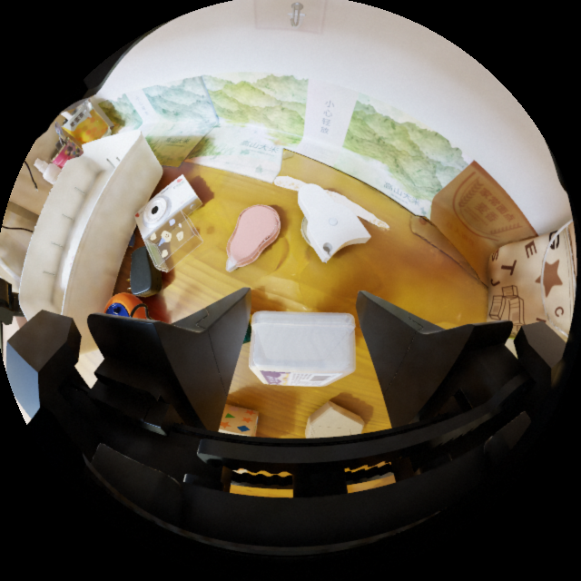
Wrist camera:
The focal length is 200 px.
quick q: the translucent plastic box at (x=275, y=361) farther from cam than the pink correction tape dispenser at (x=245, y=235)? Yes or no? No.
Distance of the white plastic gadget at (x=323, y=226) from the lens, in m? 0.194 m.
what is distance of the clear case at (x=168, y=236) to the camera
(in m) 0.200 m.
Measure the straight-line distance from the black power adapter at (x=144, y=272) to the clear case at (x=168, y=236). (in m) 0.053 m.
How far is the black power adapter at (x=144, y=272) from me, looking through this camera, in m? 0.199 m.
whats closer to the camera pixel (x=459, y=429) or pixel (x=370, y=485) Pixel (x=459, y=429).
Which object has the greater depth, pixel (x=220, y=323) or pixel (x=168, y=130)? Pixel (x=168, y=130).
